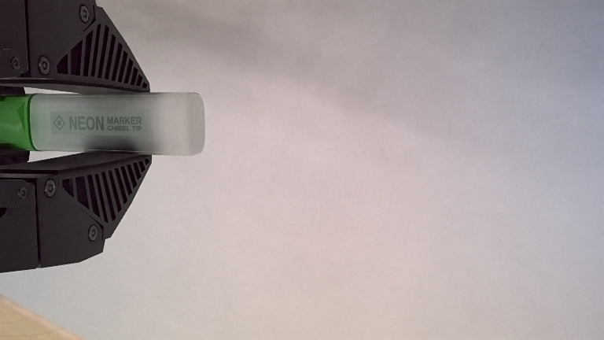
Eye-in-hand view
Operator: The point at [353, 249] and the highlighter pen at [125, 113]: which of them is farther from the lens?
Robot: The point at [353, 249].
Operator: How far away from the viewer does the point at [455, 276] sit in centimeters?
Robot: 32.8cm.
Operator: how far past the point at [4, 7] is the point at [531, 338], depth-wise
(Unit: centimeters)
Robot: 19.8cm.
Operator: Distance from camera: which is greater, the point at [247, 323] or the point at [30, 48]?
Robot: The point at [247, 323].
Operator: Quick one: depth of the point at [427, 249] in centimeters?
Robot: 33.2cm.
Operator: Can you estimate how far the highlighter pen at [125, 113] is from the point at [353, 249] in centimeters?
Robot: 20.1cm.
